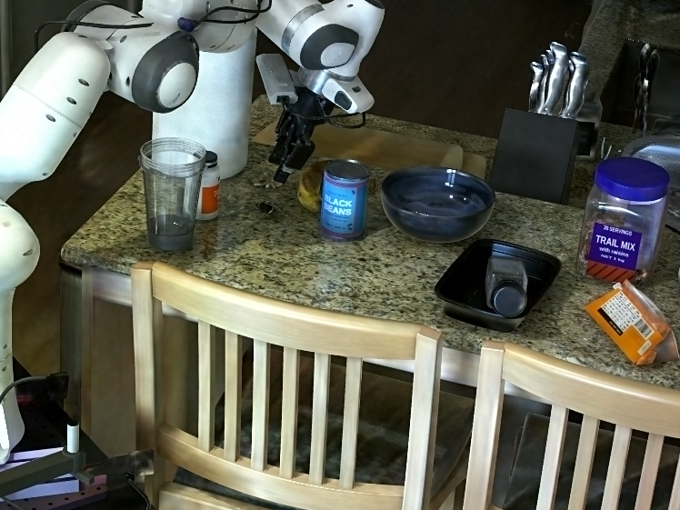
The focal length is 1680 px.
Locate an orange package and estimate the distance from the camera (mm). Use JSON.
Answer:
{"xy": [646, 323], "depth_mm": 2471}

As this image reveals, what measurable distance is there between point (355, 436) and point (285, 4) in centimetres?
68.6

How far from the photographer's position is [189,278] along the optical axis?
2.408m

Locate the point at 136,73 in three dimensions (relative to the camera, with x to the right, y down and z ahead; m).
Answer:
(-0.275, -0.246, 2.273)

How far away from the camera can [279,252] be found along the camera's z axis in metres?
2.652

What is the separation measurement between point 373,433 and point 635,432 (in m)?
0.519

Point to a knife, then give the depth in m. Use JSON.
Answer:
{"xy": [562, 69], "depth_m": 2.973}

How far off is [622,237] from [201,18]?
29.44 inches

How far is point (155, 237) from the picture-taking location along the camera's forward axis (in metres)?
2.615

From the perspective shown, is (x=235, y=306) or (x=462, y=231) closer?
(x=235, y=306)

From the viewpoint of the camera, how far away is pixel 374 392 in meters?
2.920

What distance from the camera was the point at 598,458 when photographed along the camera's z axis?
2.801m

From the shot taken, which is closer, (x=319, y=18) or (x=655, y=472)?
(x=655, y=472)

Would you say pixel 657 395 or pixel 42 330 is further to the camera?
pixel 42 330

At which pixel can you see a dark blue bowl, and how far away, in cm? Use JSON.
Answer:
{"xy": [461, 196], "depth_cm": 281.5}

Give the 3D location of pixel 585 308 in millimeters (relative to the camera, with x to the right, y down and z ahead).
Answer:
(375, 82, 2572)

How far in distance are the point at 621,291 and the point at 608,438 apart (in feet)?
1.350

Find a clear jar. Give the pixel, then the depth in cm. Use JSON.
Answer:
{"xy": [637, 232], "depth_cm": 258.2}

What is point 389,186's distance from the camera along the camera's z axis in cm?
277.9

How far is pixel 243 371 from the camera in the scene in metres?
2.977

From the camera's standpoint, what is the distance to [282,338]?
2.378 meters
